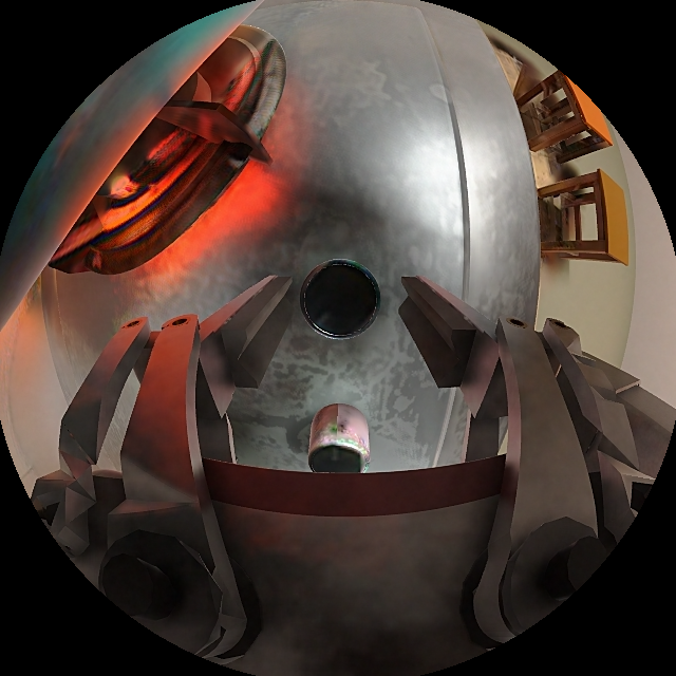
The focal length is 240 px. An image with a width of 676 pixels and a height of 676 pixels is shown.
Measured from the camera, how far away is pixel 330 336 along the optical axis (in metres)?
0.111

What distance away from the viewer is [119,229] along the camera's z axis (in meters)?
0.113

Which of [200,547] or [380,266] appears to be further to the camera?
[380,266]

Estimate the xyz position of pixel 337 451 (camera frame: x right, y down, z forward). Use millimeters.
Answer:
(0, 63, 124)

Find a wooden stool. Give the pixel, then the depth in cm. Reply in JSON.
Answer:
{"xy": [588, 248], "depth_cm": 52.3}

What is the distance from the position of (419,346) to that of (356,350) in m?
0.069

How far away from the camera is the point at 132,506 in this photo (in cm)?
1.2

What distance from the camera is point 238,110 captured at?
9.1 cm

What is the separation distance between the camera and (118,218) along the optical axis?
0.375ft

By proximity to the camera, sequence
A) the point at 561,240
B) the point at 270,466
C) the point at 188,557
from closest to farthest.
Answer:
the point at 188,557 < the point at 270,466 < the point at 561,240

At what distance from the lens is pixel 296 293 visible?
0.142m

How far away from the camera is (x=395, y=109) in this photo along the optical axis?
4.14 inches

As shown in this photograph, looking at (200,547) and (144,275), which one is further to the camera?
(144,275)

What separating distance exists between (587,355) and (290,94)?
608 millimetres

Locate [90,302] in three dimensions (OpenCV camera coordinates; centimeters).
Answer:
(-24.3, -3.5, 14.3)

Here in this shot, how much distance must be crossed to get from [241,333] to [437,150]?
0.161 metres

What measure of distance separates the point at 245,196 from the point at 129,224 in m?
0.095

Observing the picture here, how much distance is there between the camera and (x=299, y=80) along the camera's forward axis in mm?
98
